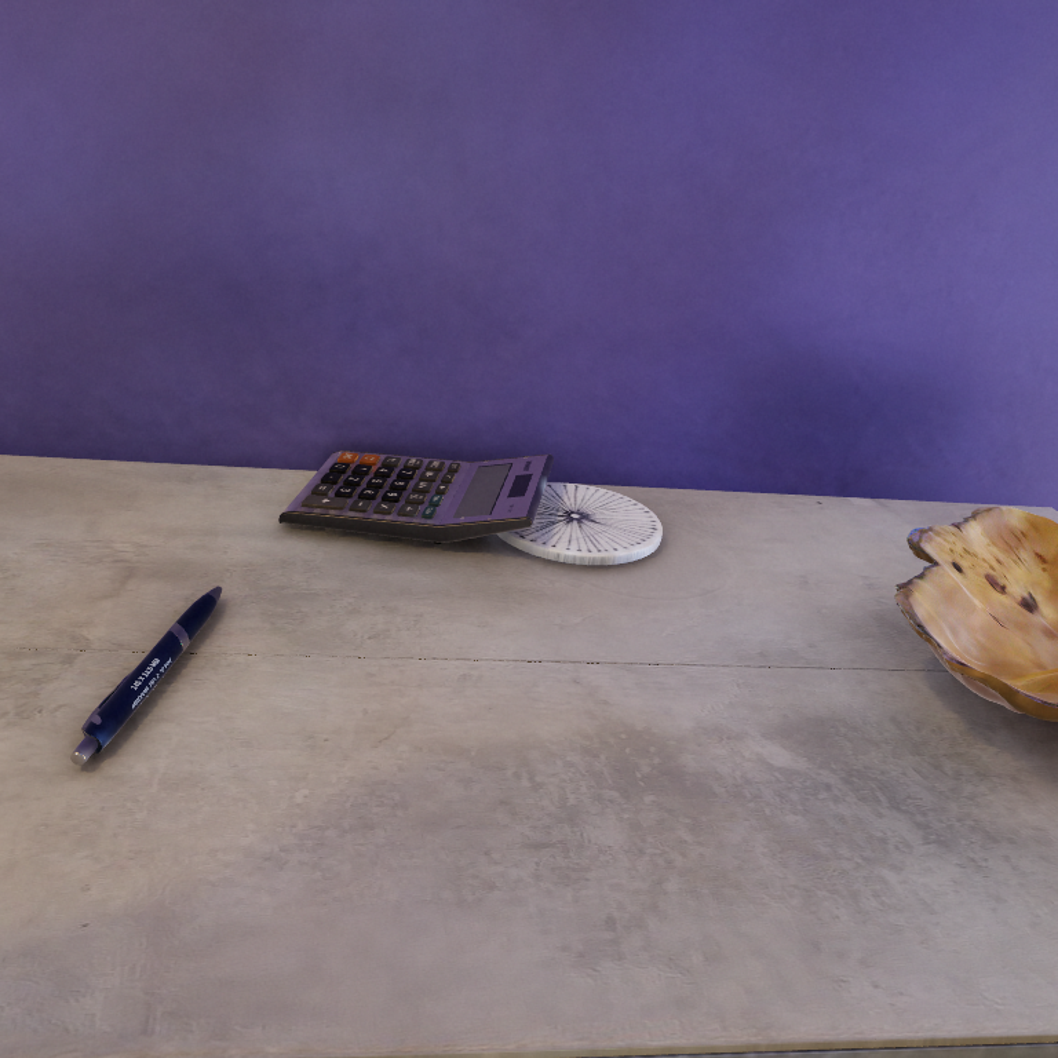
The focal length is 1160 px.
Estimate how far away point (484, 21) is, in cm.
65.3
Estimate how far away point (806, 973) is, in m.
0.39
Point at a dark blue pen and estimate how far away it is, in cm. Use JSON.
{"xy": [183, 631], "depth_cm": 52.1}
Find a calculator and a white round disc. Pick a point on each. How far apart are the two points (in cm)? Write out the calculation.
Calculator: pixel (336, 486), depth ≈ 68.1 cm
White round disc: pixel (564, 522), depth ≈ 68.0 cm
Difference in the image plane ≈ 13.5 cm
Depth difference = 68.1 − 68.0 = 0.1 cm
Total distance = √(difference in the image plane² + depth difference²) = √(13.5² + 0.1²) = 13.5 cm
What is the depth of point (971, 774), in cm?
50.4
